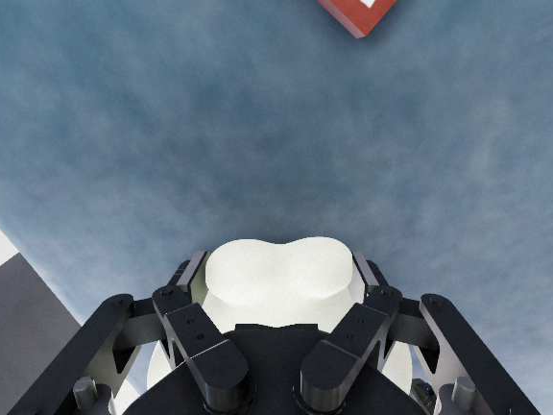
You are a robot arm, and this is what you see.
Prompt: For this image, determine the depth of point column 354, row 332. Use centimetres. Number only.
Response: 9.3

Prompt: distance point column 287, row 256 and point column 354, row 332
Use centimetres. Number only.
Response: 6.4

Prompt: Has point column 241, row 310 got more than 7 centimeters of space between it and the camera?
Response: yes

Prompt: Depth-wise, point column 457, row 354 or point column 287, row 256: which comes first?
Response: point column 457, row 354

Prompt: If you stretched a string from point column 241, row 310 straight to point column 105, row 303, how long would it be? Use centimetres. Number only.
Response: 7.0

